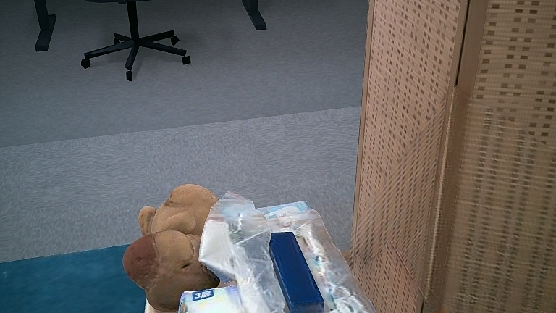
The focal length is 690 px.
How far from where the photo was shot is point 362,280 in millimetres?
1993

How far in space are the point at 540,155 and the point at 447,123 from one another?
0.179 meters

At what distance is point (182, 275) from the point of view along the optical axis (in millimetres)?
973

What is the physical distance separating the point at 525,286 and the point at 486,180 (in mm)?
271

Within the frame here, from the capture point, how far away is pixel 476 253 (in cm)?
142.9

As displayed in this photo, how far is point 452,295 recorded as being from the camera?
150.0 cm

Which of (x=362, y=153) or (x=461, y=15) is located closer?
(x=461, y=15)

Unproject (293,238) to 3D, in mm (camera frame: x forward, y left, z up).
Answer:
(1015, -23, -120)

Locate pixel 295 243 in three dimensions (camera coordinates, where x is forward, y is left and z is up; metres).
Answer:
(1.004, -0.026, -0.126)

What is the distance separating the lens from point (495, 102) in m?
1.253

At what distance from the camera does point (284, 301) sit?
93.2cm

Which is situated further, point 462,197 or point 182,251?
point 462,197

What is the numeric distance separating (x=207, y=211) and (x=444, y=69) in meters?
0.537

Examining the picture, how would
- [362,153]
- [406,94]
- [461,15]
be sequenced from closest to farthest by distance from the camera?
1. [461,15]
2. [406,94]
3. [362,153]

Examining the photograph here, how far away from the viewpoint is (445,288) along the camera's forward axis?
149.5 cm

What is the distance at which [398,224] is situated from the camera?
1.643 metres

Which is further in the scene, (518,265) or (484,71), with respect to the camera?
(518,265)

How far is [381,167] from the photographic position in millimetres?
1725

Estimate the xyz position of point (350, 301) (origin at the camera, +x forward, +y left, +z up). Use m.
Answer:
(0.936, -0.098, -0.197)

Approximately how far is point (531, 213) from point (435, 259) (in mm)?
224

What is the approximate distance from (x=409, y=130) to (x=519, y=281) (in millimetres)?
391

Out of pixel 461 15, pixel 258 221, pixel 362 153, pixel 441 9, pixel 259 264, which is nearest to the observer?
pixel 259 264

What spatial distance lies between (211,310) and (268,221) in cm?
23.2
